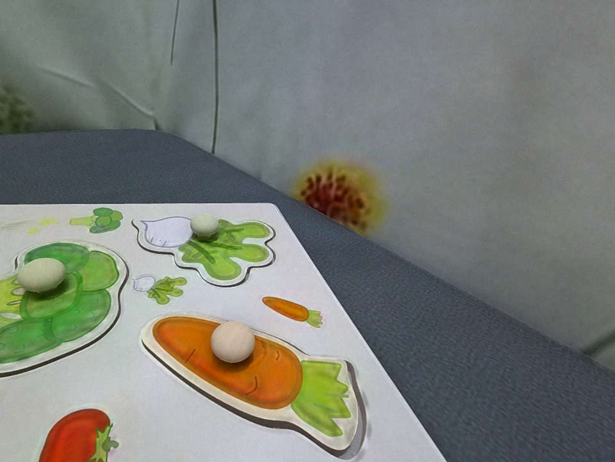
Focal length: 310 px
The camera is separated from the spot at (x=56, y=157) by 21.3 cm.
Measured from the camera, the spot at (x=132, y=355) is 8.9 cm away.
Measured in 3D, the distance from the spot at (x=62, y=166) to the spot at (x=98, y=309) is 16.5 cm.
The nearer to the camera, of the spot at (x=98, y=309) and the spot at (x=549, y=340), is the spot at (x=98, y=309).
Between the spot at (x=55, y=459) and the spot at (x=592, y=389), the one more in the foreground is the spot at (x=55, y=459).
